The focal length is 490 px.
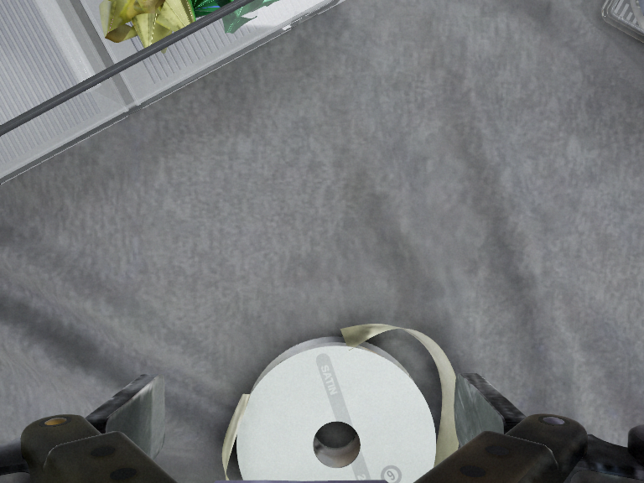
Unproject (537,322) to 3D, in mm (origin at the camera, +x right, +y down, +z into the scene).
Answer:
(98, 37, 224)

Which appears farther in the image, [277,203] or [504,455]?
[277,203]

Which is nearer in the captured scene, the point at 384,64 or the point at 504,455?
the point at 504,455

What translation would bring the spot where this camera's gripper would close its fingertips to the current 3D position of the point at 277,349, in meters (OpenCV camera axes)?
(-0.017, 0.000, 0.069)

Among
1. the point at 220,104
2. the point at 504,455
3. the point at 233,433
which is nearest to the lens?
the point at 504,455

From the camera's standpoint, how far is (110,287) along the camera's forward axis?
22.2 centimetres

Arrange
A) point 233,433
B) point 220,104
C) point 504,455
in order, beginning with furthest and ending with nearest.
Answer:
point 220,104
point 233,433
point 504,455

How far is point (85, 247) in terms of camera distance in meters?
0.224

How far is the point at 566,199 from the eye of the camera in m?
0.224

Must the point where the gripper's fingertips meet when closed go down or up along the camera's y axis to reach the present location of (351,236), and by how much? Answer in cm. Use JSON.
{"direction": "up", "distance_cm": 5.1}

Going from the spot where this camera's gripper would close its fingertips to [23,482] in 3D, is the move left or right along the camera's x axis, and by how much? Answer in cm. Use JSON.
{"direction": "left", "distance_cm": 5.2}

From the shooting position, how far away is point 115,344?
0.224m

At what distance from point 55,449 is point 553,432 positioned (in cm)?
8.7

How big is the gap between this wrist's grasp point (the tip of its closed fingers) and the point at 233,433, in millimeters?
63

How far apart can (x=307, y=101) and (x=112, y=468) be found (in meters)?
0.182

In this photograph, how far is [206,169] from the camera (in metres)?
0.224

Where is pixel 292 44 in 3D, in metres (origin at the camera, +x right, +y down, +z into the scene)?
(-0.013, -0.088, 0.221)

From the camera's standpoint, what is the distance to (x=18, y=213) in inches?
8.81

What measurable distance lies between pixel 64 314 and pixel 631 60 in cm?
28.1

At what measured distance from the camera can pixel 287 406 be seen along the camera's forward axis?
0.205 m

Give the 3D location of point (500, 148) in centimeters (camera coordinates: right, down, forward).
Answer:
(7.9, -4.2, 21.9)

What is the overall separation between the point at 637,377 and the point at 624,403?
13 millimetres

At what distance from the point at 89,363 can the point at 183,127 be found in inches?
4.44

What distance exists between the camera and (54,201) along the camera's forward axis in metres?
0.223

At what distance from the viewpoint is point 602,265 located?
8.87 inches

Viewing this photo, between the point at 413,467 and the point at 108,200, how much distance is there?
6.98 inches

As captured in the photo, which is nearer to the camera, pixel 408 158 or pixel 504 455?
pixel 504 455
